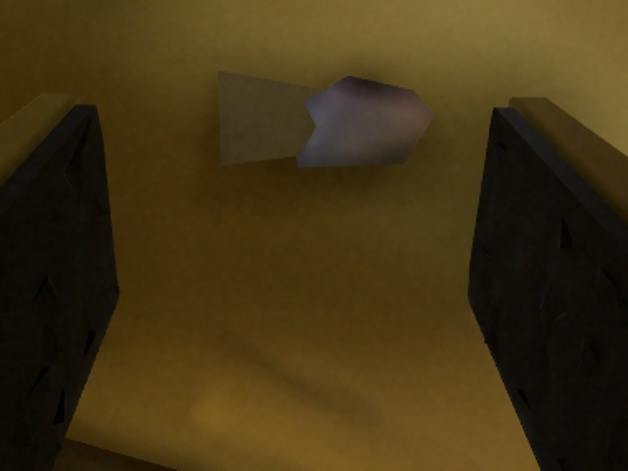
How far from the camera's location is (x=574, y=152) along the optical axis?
0.06 metres

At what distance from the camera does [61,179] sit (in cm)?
6.2

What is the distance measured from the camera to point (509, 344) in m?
0.07

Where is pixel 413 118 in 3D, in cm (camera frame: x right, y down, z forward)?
(1.7, -2.0, 12.5)

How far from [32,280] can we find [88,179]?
18 millimetres

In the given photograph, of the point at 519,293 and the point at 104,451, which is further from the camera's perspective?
the point at 104,451

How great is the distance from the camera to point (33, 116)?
0.07 meters

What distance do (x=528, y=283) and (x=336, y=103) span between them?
0.220 feet

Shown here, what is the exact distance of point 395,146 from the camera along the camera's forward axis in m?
0.12

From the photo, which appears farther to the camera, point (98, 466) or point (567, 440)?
point (98, 466)

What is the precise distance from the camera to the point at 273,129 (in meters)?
0.12

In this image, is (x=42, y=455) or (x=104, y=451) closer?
(x=42, y=455)

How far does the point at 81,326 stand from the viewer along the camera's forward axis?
6.9cm

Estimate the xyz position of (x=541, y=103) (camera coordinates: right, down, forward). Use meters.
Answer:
(0.023, -0.014, 0.075)

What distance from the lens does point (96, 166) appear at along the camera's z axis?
0.240 feet

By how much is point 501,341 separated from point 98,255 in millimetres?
42
